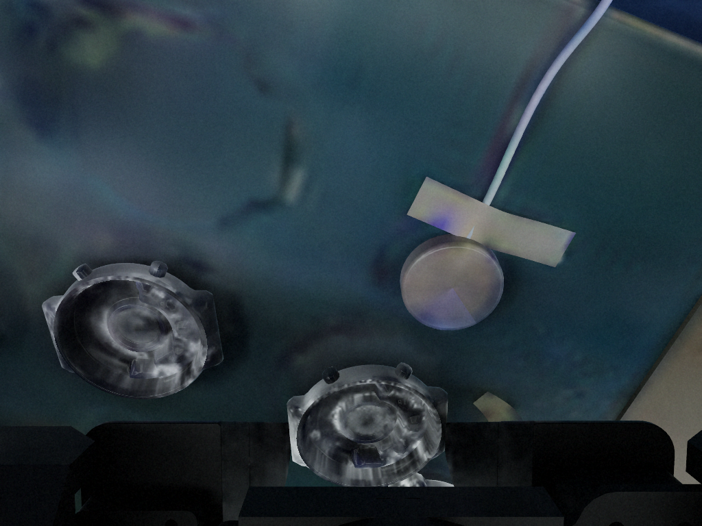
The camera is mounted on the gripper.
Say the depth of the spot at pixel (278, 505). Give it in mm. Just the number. 98
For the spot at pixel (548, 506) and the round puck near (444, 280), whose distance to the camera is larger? round puck near (444, 280)
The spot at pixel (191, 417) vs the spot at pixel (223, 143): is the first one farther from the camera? Yes
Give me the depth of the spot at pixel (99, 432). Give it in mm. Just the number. 129
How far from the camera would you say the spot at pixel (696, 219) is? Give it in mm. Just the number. 181
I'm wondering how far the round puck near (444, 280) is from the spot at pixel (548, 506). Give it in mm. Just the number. 91
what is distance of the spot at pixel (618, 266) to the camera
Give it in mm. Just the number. 189
